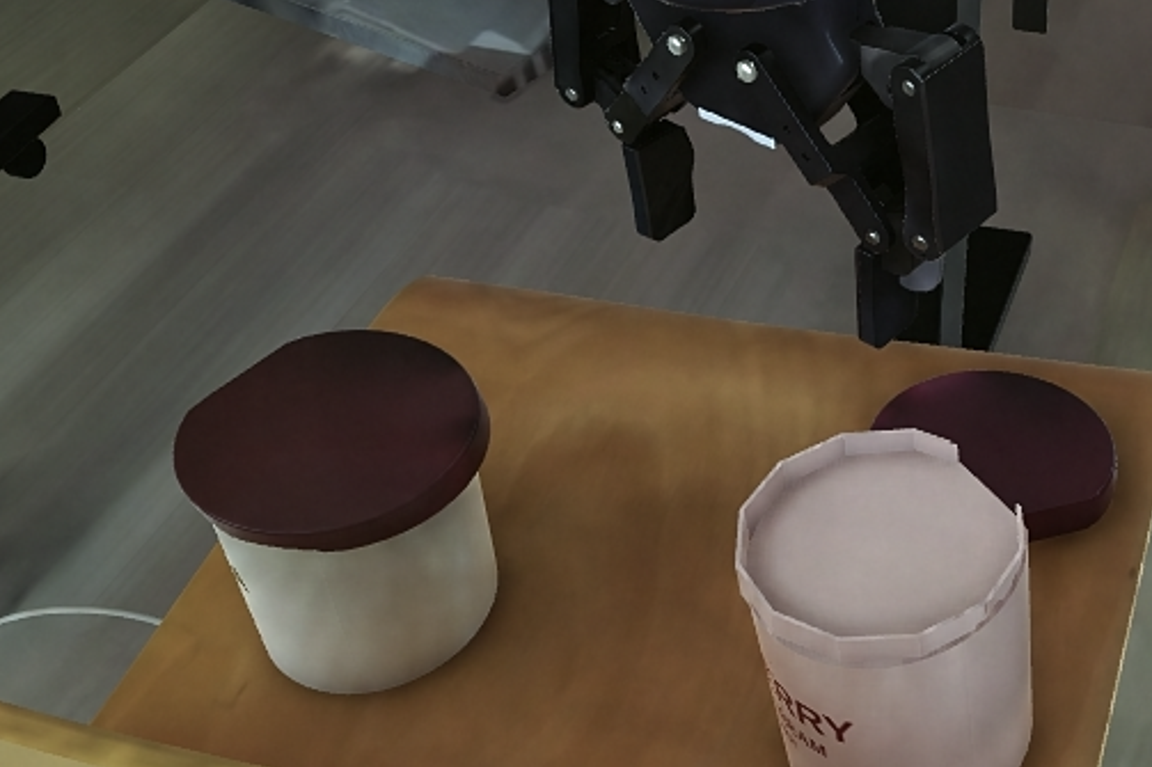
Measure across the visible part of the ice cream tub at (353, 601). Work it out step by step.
Real span ~ 8.8 cm
Edges: (252, 616), (496, 568)
Span in pixels = sqrt((496 - 252)**2 + (616 - 568)**2) = 249 px
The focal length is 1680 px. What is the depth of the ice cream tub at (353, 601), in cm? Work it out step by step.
Distance = focal length * real span / span in pixels = 1680 * 8.8 / 249 = 59.4 cm
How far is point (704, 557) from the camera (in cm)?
64.3
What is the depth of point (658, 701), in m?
0.598
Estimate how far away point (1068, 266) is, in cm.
172.8
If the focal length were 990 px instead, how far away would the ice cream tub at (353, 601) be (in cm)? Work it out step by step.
Distance = focal length * real span / span in pixels = 990 * 8.8 / 249 = 35.0 cm
